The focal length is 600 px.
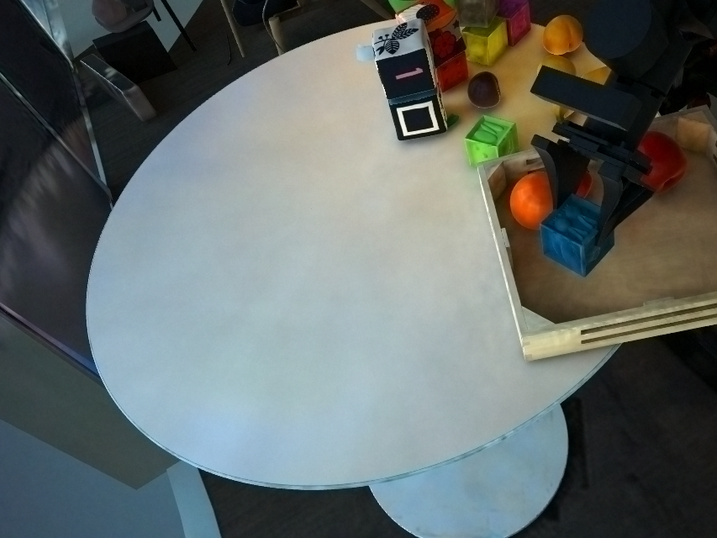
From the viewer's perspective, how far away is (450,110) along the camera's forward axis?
98.4 centimetres

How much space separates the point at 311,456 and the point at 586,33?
521mm

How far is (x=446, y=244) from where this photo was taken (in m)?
0.82

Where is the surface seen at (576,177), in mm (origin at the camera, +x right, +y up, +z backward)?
(234, 98, -639)

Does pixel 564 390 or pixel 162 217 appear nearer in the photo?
pixel 564 390

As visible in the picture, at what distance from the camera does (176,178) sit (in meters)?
1.09

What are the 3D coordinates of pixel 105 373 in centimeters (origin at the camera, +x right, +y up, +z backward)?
(-35.6, -14.7, -86.6)

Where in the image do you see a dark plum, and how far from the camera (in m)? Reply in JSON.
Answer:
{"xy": [484, 87], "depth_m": 0.923}

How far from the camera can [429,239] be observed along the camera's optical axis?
835 millimetres

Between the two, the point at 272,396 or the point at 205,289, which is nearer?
the point at 272,396

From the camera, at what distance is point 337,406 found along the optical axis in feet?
2.38

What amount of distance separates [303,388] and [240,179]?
43.4 cm

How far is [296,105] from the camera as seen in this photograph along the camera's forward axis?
1119 millimetres

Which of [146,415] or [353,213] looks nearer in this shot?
[146,415]

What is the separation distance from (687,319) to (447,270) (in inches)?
11.39

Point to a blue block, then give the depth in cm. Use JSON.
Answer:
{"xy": [561, 225], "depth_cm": 62.6}

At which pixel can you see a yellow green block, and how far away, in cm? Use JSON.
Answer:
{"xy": [494, 37], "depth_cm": 100.1}

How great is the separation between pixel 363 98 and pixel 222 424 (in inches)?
24.10

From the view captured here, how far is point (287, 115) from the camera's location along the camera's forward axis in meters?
1.11

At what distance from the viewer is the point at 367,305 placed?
0.80 metres
